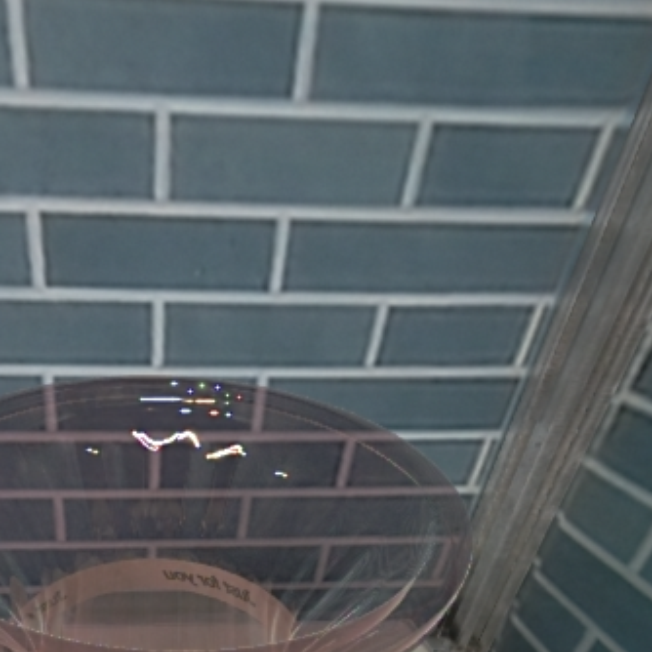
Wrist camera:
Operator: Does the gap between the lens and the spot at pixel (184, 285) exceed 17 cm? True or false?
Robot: True.
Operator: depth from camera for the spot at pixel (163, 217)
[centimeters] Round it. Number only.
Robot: 27
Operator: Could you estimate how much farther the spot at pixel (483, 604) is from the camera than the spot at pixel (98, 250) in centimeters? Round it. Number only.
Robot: 11
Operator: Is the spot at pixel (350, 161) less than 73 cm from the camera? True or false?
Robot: True.
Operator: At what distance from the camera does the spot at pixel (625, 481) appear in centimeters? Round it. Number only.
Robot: 33
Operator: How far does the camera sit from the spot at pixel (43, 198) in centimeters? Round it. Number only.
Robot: 24
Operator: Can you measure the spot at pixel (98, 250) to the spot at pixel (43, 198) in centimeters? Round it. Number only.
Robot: 3
